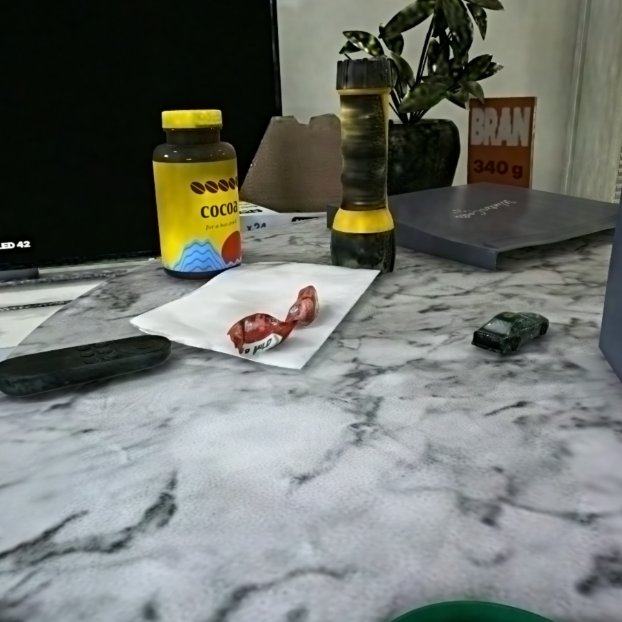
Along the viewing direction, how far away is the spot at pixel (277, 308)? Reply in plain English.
Along the camera's viewing axis, the spot at pixel (277, 308) is 515 mm out.
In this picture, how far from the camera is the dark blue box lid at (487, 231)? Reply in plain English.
Along the camera's viewing axis, the dark blue box lid at (487, 231) is 694 mm out.
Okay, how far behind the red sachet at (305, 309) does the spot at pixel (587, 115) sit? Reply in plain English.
With the red sachet at (305, 309) set to zero depth, the spot at pixel (587, 115) sits at 1056 mm.
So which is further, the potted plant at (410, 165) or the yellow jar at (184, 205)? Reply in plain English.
Of the potted plant at (410, 165) and the yellow jar at (184, 205), the camera is farther from the potted plant.
